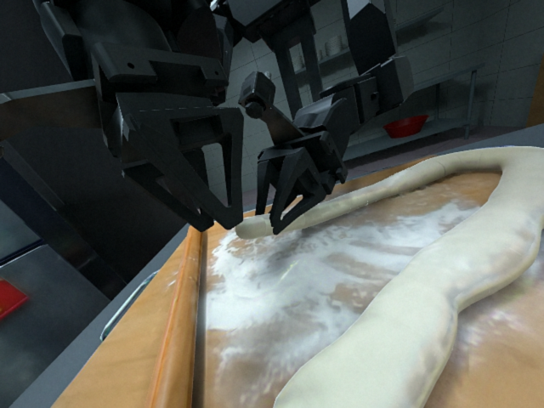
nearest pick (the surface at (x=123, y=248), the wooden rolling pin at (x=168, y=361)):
the wooden rolling pin at (x=168, y=361)
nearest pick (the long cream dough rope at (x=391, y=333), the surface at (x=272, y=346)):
the long cream dough rope at (x=391, y=333)
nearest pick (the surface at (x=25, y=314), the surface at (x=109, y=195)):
the surface at (x=25, y=314)
